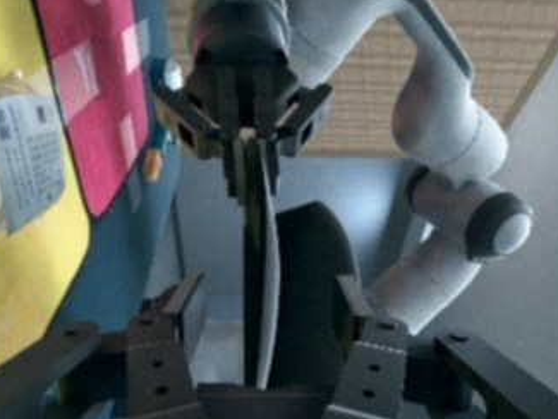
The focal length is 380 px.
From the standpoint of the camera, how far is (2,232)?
0.256 m

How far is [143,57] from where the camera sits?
2.027ft

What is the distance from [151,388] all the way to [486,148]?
567 millimetres

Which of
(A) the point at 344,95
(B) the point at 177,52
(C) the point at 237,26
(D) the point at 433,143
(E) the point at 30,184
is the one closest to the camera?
(E) the point at 30,184

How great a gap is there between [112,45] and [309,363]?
1.418 ft

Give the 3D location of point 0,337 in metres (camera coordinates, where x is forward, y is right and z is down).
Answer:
(0.253, -0.184, 0.085)

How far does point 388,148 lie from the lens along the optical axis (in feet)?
3.961

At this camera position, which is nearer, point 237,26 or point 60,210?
point 237,26

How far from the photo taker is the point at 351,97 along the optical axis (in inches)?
41.47

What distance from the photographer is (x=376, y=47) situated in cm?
94.6

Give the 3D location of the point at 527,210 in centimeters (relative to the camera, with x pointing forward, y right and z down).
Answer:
(55.1, 35.8, 0.1)

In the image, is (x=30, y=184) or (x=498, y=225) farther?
(x=498, y=225)

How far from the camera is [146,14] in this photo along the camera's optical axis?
0.640 metres

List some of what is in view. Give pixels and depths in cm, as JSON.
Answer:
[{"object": "wrapped bread", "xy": [4, 172], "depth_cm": 18.7}, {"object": "pink cloth", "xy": [79, 40], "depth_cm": 37.6}]

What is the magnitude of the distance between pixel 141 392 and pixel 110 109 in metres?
0.453

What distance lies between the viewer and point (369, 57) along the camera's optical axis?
967mm

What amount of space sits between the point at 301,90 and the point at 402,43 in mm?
787

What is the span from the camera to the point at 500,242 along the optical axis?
1.804 feet
